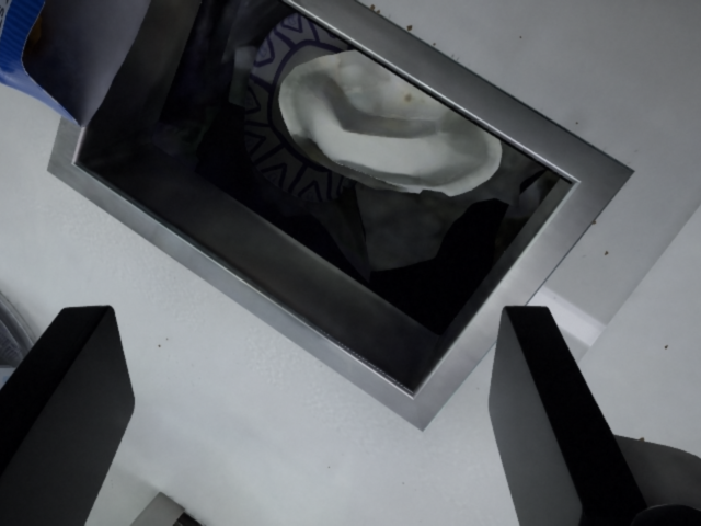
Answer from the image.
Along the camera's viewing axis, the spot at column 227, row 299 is 38 cm out.
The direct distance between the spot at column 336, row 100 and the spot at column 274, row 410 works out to 23 cm.
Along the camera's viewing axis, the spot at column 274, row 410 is 40 cm out.
